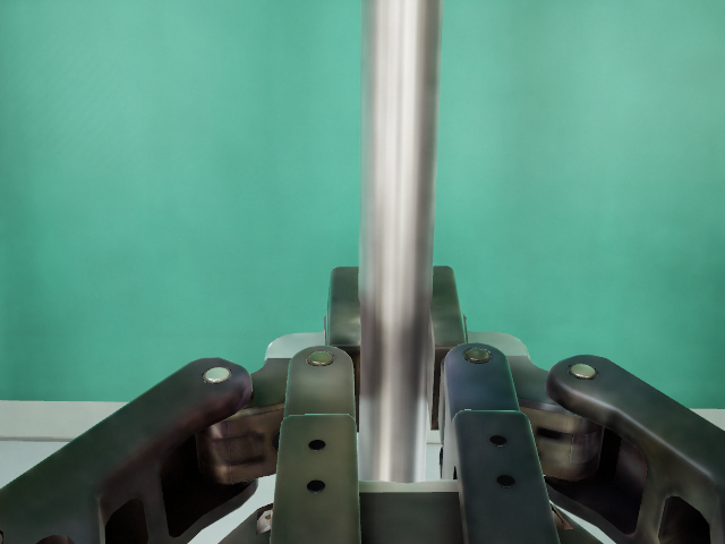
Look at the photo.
**distance from camera to the spot at (141,261) (inches)?**
10.0

**the camera and the spot at (272,360) more than 13 in apart?**
No.

**Estimate depth: the spot at (580,171). Report lengths in inches.**
9.6

**If I'm looking through this camera, how far away is the spot at (614,427) (inches)?**
5.4

